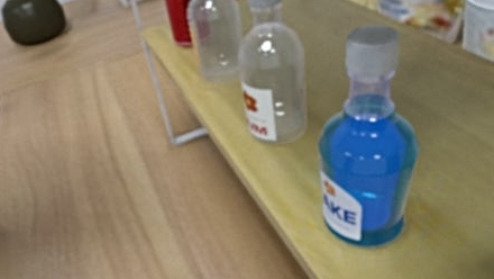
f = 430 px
Looking at the small clear bottle @ (285, 120), how wide is it? Answer in millimetres. 38
Along the viewing direction, how far away is the small blue bottle @ (371, 140)? Answer in millimetres. 176
